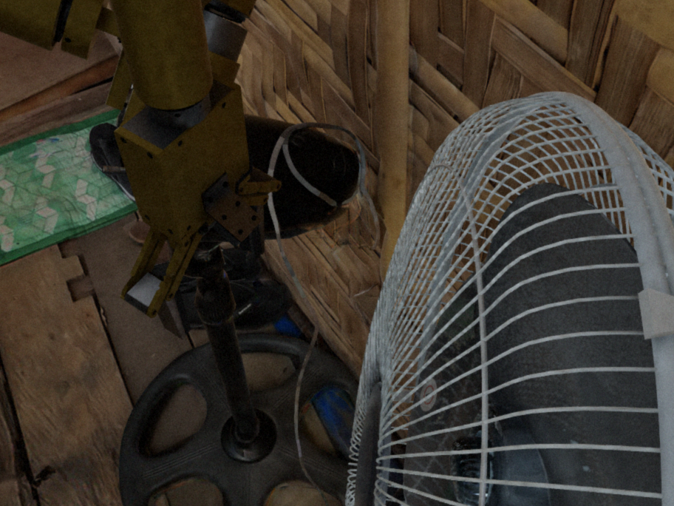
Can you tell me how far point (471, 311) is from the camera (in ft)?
1.950

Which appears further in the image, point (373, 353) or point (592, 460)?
point (373, 353)

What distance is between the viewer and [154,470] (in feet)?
4.579

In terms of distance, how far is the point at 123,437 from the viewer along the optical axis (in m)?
1.435

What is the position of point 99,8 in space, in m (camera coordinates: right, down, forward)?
(-0.188, -0.193, 0.570)

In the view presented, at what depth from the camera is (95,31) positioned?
23.50 inches

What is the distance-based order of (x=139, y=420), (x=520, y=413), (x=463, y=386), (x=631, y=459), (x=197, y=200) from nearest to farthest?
(x=520, y=413) → (x=631, y=459) → (x=197, y=200) → (x=463, y=386) → (x=139, y=420)

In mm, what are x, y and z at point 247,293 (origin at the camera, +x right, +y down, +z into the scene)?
(-200, 90, 1613)

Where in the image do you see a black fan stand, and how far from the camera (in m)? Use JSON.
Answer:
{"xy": [262, 435], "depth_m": 1.359}

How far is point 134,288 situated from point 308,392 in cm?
96.8

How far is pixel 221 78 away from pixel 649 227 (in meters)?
0.316

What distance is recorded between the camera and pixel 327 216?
81.3 cm

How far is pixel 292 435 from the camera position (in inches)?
54.93

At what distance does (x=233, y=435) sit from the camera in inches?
53.38

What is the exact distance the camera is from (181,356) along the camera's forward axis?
154.6 centimetres

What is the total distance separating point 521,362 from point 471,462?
7.1cm

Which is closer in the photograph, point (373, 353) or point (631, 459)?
point (631, 459)

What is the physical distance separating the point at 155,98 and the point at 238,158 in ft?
0.346
